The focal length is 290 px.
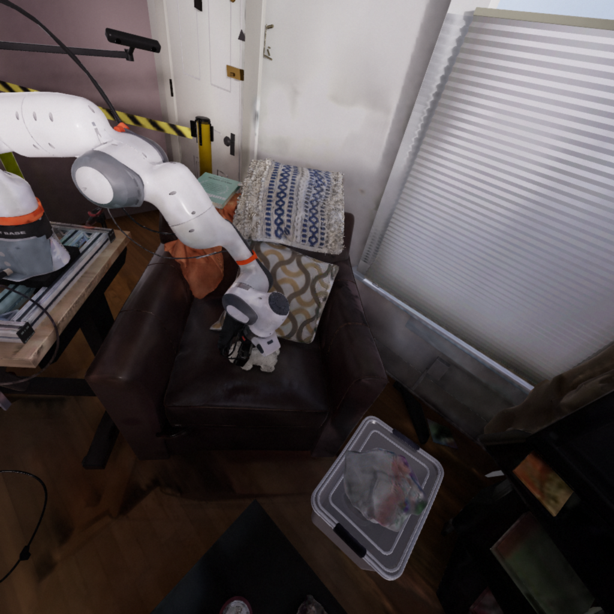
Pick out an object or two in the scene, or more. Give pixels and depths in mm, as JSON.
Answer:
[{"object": "barrier post", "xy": [204, 143], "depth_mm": 1368}, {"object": "plastic bag", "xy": [367, 473], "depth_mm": 964}]

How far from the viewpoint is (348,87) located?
1.24 m

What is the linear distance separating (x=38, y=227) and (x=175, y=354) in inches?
21.40

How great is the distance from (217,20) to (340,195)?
1.30 metres

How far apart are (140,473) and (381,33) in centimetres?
195.4

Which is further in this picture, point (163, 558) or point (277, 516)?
point (277, 516)

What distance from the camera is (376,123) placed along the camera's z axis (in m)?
1.22

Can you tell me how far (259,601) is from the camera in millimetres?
637

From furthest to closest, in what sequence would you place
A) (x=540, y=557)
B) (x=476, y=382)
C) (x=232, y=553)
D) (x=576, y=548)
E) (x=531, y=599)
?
(x=476, y=382) > (x=540, y=557) > (x=531, y=599) > (x=576, y=548) > (x=232, y=553)

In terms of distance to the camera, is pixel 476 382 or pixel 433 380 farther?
pixel 433 380

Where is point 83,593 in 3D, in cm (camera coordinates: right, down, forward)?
(-70.4, 90.0, 89.8)

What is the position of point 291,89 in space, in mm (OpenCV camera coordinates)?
(-77, -1088, 1429)

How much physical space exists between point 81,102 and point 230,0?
4.892ft

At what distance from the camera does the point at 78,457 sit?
3.771 feet

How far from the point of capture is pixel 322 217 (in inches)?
43.61

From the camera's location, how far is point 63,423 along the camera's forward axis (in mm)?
1225

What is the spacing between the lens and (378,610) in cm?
99.3

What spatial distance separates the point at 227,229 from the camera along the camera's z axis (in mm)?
702
